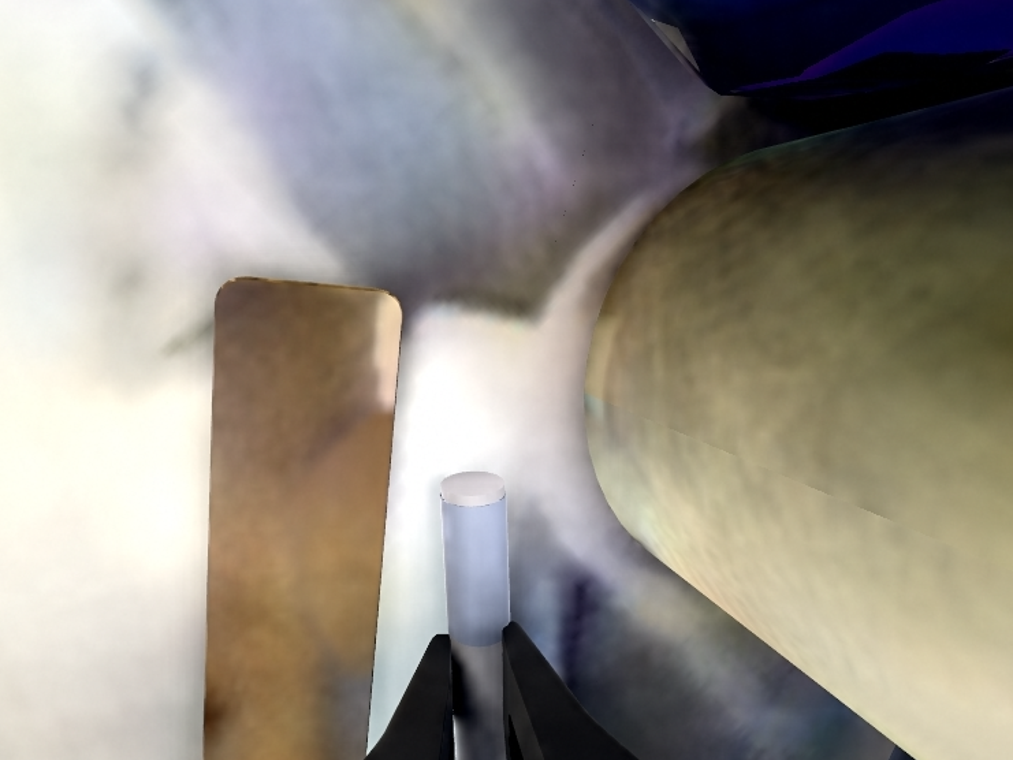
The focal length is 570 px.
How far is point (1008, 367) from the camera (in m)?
0.04
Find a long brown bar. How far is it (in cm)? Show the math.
Position in the image: (272, 584)
Opposite edges: (206, 590), (379, 595)
Size in pixels = √((379 − 206)² + (595 − 590)²) = 173 px
True size ≈ 2.7 cm
Depth = focal length × true size ÷ size in pixels = 570 × 2.7 ÷ 173 = 8.9 cm
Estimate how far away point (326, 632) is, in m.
0.09
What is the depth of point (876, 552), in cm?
5.3
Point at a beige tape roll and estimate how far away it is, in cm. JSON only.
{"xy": [897, 387], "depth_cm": 5.2}
